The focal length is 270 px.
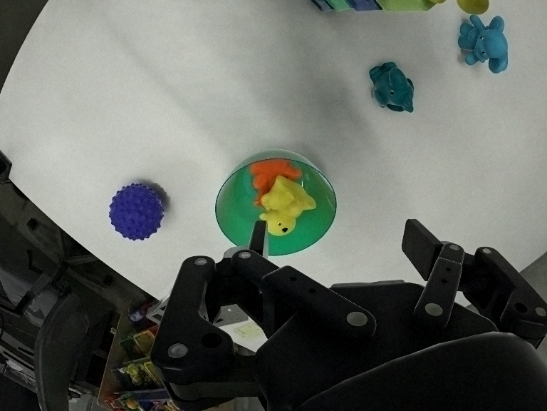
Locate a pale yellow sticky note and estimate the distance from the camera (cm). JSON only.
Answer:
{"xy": [253, 332], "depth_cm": 67.9}

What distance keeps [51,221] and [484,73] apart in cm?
188.1

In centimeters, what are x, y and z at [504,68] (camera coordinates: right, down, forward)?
(28.7, -17.0, 22.2)

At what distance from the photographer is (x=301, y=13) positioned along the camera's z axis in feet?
0.88

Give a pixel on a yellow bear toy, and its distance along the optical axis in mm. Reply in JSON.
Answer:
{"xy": [278, 217], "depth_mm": 362}

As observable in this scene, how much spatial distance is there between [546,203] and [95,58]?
1.00 metres

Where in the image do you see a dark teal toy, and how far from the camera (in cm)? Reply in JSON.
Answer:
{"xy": [387, 85], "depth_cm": 28.5}

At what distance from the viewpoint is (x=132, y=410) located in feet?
3.29

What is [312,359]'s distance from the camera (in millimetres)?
65

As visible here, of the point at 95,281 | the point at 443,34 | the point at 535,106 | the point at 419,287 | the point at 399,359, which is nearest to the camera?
the point at 399,359

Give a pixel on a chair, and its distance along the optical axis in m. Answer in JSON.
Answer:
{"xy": [71, 334], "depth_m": 0.984}

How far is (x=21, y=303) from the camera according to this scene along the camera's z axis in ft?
2.48

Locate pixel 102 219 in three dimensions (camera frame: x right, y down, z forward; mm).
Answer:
(-315, 26, 435)

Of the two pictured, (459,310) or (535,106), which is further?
(535,106)

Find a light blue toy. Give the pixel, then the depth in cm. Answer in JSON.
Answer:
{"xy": [488, 43], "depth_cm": 21.5}

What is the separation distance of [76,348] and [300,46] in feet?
5.23

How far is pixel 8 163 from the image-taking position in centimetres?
33.7

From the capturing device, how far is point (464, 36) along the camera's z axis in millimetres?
262

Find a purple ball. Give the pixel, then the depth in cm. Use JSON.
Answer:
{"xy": [142, 216], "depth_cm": 34.5}

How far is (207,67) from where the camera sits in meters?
0.30

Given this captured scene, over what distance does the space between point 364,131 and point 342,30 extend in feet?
0.47

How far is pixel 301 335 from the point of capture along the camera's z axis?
0.241 ft
